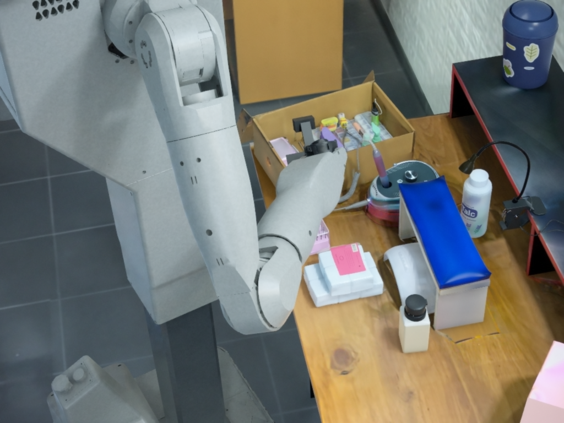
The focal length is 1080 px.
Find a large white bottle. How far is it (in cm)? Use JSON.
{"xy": [476, 200], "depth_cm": 236.6}
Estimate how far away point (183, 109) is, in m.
1.643
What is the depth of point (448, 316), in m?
2.239
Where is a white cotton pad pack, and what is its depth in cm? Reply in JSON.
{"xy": [343, 264], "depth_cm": 231.4}
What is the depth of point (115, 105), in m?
1.857
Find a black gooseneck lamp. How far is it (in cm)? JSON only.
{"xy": [511, 216], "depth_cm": 228.0}
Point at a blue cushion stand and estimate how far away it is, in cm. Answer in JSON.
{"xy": [444, 234], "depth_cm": 223.4}
